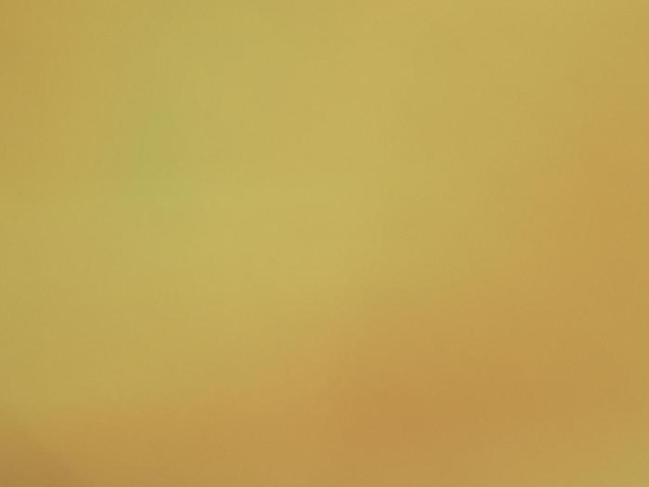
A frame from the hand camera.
So how far is the point at (288, 409) from the point at (130, 200)?
Options: 3.1 cm | 1.5 cm
=> 1.5 cm
Distance of the point at (204, 154) from the lens?
Options: 6.8 cm | 4.4 cm
=> 6.8 cm
How far from the camera would you say the point at (472, 58) is?
Options: 7.2 cm | 3.5 cm | 14.8 cm
=> 7.2 cm
Camera-to-point at (403, 33) range?
Options: 15.7 cm | 7.3 cm
=> 7.3 cm
Quick check: how far is the point at (32, 263) from the point at (472, 58)?
Options: 4.4 cm | 2.7 cm
=> 2.7 cm
